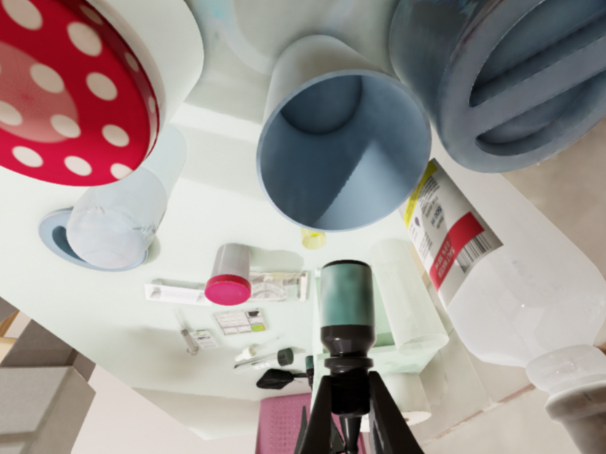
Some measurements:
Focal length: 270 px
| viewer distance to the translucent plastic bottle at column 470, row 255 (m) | 0.143 |
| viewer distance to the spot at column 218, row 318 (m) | 0.444 |
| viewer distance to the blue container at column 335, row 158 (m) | 0.216 |
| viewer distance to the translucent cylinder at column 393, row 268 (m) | 0.307 |
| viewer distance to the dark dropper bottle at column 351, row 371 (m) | 0.097 |
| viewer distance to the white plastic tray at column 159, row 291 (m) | 0.387 |
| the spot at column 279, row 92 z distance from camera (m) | 0.129 |
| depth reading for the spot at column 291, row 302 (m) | 0.429 |
